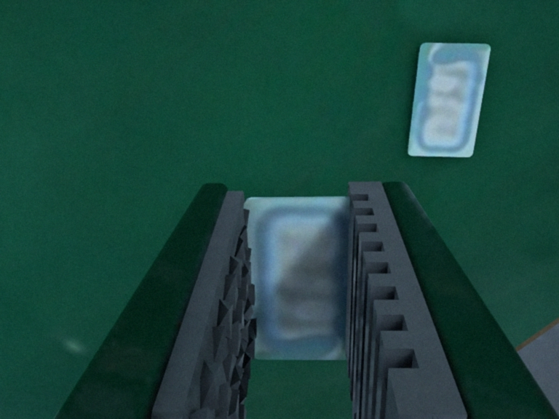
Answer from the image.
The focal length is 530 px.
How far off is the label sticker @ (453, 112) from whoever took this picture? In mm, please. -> 117
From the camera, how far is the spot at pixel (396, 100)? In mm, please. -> 118
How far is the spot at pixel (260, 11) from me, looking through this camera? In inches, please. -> 4.4
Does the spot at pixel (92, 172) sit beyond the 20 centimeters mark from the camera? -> No.
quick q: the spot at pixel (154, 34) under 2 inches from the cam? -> No.
